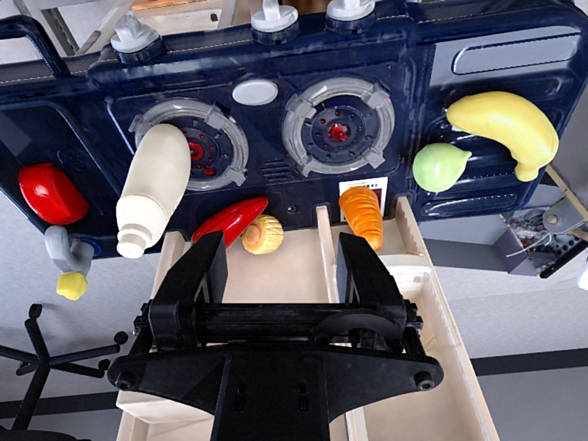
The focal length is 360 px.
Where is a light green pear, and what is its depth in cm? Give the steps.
Pixel: (438, 175)
Edges: (427, 189), (448, 144)
Apparent span = sqrt((448 - 427)^2 + (189 - 144)^2) = 50 px
Physical span: about 3.6 cm
Distance = focal length * physical span / apparent span = 360 * 3.6 / 50 = 25.9 cm
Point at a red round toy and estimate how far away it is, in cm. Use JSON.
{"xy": [47, 182], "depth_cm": 29.8}
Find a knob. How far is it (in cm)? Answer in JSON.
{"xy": [133, 40], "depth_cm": 22.0}
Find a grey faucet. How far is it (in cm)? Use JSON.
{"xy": [77, 267], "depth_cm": 32.3}
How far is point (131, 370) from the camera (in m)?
0.11
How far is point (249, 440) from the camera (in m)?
0.08
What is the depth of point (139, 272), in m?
1.31
